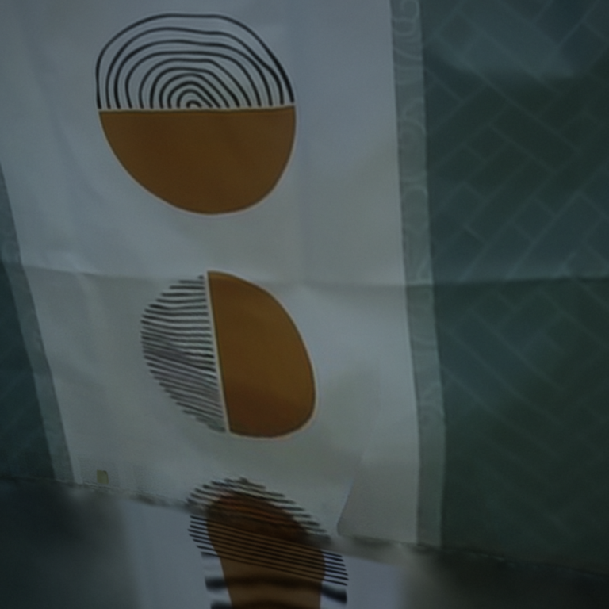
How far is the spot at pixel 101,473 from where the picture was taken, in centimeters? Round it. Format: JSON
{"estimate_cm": 91}
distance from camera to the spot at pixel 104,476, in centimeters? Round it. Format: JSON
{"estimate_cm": 91}
